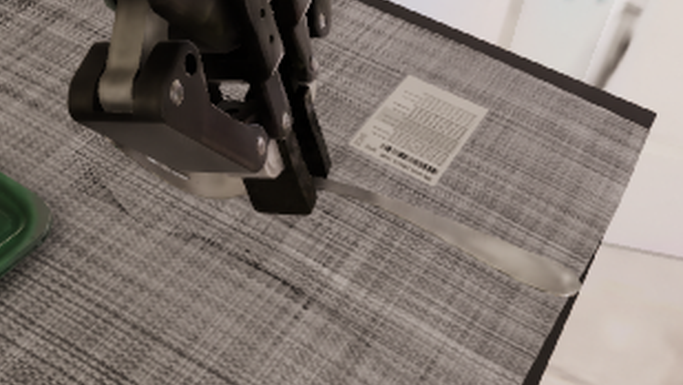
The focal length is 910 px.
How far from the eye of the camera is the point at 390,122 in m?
0.431

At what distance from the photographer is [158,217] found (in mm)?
380

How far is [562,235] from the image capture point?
0.396 m

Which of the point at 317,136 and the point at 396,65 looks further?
the point at 396,65

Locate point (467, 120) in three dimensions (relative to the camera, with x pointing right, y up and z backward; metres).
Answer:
(0.061, 0.035, -0.437)

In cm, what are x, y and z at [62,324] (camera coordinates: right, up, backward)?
(-10.3, -4.9, -34.2)

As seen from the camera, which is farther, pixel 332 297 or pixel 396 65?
pixel 396 65

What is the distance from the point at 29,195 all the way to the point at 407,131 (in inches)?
6.63

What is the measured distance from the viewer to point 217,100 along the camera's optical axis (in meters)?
0.287

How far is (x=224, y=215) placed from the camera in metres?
0.385

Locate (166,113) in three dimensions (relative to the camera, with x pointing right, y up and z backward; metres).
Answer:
(-0.041, 0.019, -0.218)

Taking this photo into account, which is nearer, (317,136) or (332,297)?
(317,136)

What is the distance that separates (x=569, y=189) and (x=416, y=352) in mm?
119

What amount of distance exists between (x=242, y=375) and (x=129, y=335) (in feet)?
0.148

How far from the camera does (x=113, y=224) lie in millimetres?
375

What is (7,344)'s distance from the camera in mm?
335

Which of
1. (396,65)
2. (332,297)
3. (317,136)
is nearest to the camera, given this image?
(317,136)

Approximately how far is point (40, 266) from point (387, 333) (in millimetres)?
136

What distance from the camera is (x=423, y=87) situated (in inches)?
17.72

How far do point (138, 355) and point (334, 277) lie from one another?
82mm

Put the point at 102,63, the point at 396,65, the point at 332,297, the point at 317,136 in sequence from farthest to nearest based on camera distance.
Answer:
the point at 396,65, the point at 332,297, the point at 317,136, the point at 102,63

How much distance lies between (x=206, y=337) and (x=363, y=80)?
0.164m

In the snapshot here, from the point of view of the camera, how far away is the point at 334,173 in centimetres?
40.6
